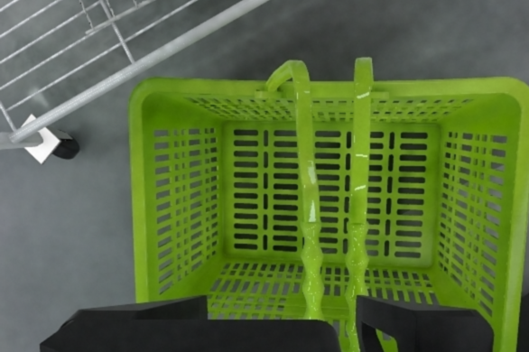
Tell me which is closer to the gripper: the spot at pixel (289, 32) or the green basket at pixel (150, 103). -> green basket
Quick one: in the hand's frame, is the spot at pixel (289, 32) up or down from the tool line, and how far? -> 0.184 m up
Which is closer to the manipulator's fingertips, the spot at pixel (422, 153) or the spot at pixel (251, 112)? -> spot at pixel (251, 112)
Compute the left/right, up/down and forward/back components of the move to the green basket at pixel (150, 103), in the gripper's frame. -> 0.124 m left / 0.094 m up / 0.218 m forward
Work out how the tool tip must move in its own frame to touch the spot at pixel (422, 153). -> 0.168 m right / 0.035 m up / 0.346 m forward
